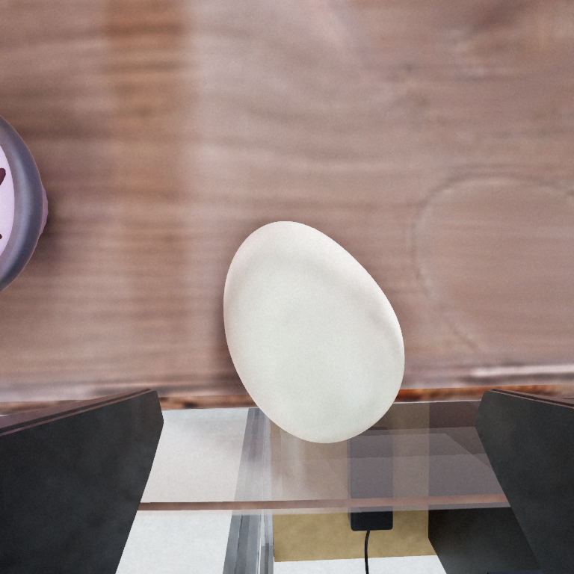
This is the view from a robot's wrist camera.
From the lens, the point at (349, 16) is about twelve centimetres away.
The point at (161, 1) is at a depth of twelve centimetres.
The point at (297, 181) sits thirteen centimetres from the camera.
